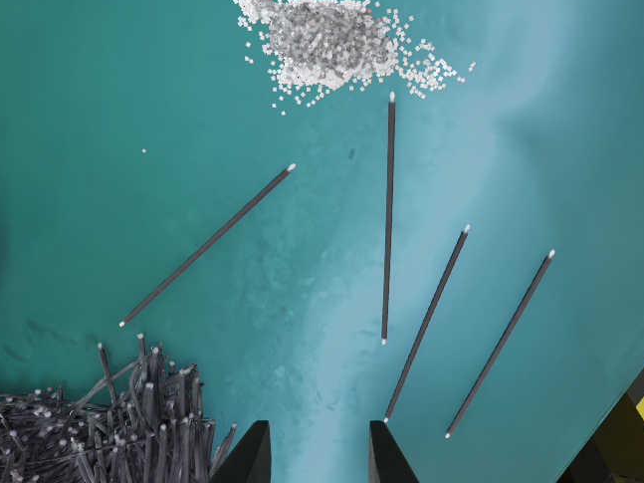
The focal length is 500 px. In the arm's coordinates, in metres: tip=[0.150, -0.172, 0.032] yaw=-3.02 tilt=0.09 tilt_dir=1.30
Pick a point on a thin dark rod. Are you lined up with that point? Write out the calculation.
Thin dark rod: pixel (384, 306)
Going straight down, the gripper lands at: (334, 259)
Offset right in the picture ≈ 0.019 m
Offset up in the picture ≈ -0.018 m
Picture right, in the arm's axes = (cos(yaw), sin(yaw)) = (cos(-3.02), sin(-3.02)) = (-0.993, -0.121)
Picture up, in the arm's axes = (-sin(yaw), cos(yaw)) = (0.121, -0.993)
Move = offset right * picture right + offset up * picture up = 0.019 * (-0.993, -0.121) + (-0.018) * (0.121, -0.993) = (-0.021, 0.016) m
New position = tip + move = (0.150, -0.172) + (-0.021, 0.016) = (0.129, -0.156) m
Distance to move = sqrt((-0.021)^2 + 0.016^2) = 0.026 m
Lined up (within 0.02 m)? 0.026 >= 0.02, so no
